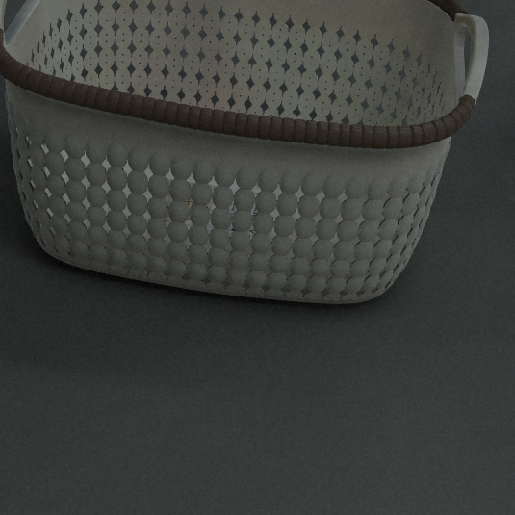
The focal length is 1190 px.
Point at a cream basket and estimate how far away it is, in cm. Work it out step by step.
Pixel: (213, 171)
Edges: (6, 81), (448, 151)
Size in the image = √((448 − 6)² + (151 − 81)²) = 448 px
Actual size ≈ 25.4 cm
Distance from the camera = focal length × actual size / size in the image = 1190 × 25.4 / 448 = 67.5 cm
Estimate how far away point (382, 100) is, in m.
0.88
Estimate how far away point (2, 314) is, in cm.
71.8
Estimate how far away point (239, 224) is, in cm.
70.1
